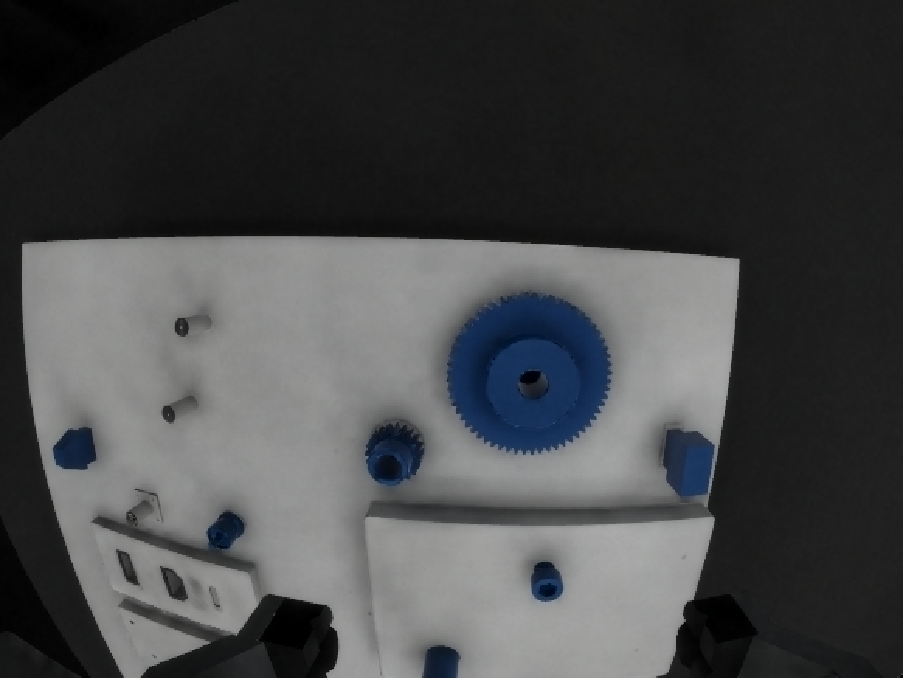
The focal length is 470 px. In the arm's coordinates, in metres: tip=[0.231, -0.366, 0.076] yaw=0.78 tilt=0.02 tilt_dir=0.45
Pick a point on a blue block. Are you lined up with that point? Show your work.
Blue block: at (73, 450)
Spot straight below the gripper: (499, 460)
Error right in the image ≈ -0.222 m
Error up in the image ≈ -0.011 m, ignoring height (the point only appears above the landing spot because of the viewpoint)
Image right, in the arm's axes = (cos(yaw), sin(yaw)) = (cos(0.78), sin(0.78)) = (0.711, 0.703)
Image up, in the arm's axes = (-sin(yaw), cos(yaw)) = (-0.703, 0.711)
Move = error right × image right + error up × image up = -0.222 × (0.711, 0.703) + (-0.011) × (-0.703, 0.711) = (-0.150, -0.164) m
New position = tip + move = (0.231, -0.366) + (-0.150, -0.164) = (0.081, -0.530) m
Distance to move = √((-0.150)² + (-0.164)²) = 0.222 m
Lined up (within 0.02 m)? 0.222 ≥ 0.02, so no
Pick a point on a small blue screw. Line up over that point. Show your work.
Small blue screw: at (548, 576)
Spot straight below the gripper: (499, 460)
Error right in the image ≈ 0.019 m
Error up in the image ≈ -0.040 m
Image right, in the arm's axes = (cos(yaw), sin(yaw)) = (cos(0.78), sin(0.78)) = (0.711, 0.703)
Image up, in the arm's axes = (-sin(yaw), cos(yaw)) = (-0.703, 0.711)
Move = error right × image right + error up × image up = 0.019 × (0.711, 0.703) + (-0.040) × (-0.703, 0.711) = (0.042, -0.015) m
New position = tip + move = (0.231, -0.366) + (0.042, -0.015) = (0.273, -0.381) m
Distance to move = √(0.042² + (-0.015)²) = 0.045 m
Already lined up (within 0.02 m)? 0.045 ≥ 0.02, so no
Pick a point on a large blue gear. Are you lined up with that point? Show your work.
Large blue gear: at (539, 416)
Spot straight below the gripper: (499, 460)
Error right in the image ≈ 0.013 m
Error up in the image ≈ 0.026 m
Image right, in the arm's axes = (cos(yaw), sin(yaw)) = (cos(0.78), sin(0.78)) = (0.711, 0.703)
Image up, in the arm's axes = (-sin(yaw), cos(yaw)) = (-0.703, 0.711)
Move = error right × image right + error up × image up = 0.013 × (0.711, 0.703) + 0.026 × (-0.703, 0.711) = (-0.009, 0.028) m
New position = tip + move = (0.231, -0.366) + (-0.009, 0.028) = (0.222, -0.338) m
Distance to move = √((-0.009)² + 0.028²) = 0.029 m
Lined up (within 0.02 m)? 0.029 ≥ 0.02, so no
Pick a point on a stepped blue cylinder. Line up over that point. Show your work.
Stepped blue cylinder: at (216, 537)
Spot straight below the gripper: (499, 460)
Error right in the image ≈ -0.130 m
Error up in the image ≈ -0.042 m
Image right, in the arm's axes = (cos(yaw), sin(yaw)) = (cos(0.78), sin(0.78)) = (0.711, 0.703)
Image up, in the arm's axes = (-sin(yaw), cos(yaw)) = (-0.703, 0.711)
Move = error right × image right + error up × image up = -0.130 × (0.711, 0.703) + (-0.042) × (-0.703, 0.711) = (-0.063, -0.121) m
New position = tip + move = (0.231, -0.366) + (-0.063, -0.121) = (0.168, -0.487) m
Distance to move = √((-0.063)² + (-0.121)²) = 0.136 m
Already lined up (within 0.02 m)? 0.136 ≥ 0.02, so no
